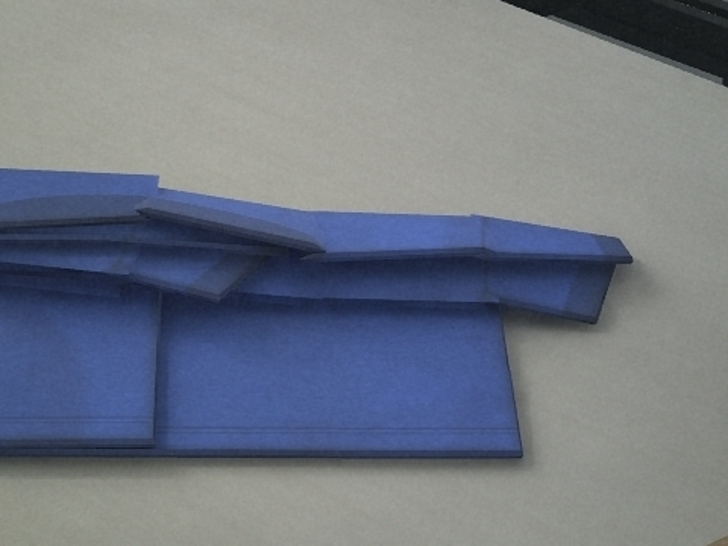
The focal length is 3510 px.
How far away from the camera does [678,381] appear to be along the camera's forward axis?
4.903ft

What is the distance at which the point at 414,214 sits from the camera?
1594 millimetres

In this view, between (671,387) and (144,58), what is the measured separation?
41.8 cm

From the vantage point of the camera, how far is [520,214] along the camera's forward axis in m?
1.637

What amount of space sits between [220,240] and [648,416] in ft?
0.695

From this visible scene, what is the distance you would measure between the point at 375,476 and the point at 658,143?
356 millimetres

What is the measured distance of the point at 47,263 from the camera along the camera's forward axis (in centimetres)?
152.4

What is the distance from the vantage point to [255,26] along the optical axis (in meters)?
1.832

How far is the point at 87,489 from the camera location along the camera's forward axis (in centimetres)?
140.3

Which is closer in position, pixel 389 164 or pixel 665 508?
pixel 665 508

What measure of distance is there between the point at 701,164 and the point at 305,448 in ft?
1.133

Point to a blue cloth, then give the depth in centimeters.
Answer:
[340, 369], 148.7 centimeters

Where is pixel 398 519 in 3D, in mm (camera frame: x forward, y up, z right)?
(1387, -97, 13)

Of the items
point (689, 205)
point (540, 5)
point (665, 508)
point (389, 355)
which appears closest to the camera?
point (665, 508)

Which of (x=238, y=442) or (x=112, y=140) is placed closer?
(x=238, y=442)

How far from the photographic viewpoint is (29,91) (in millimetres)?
1751

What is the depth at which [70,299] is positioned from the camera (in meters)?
1.530

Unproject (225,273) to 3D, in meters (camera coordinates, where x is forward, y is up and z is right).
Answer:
(1.530, 0.000, -0.060)
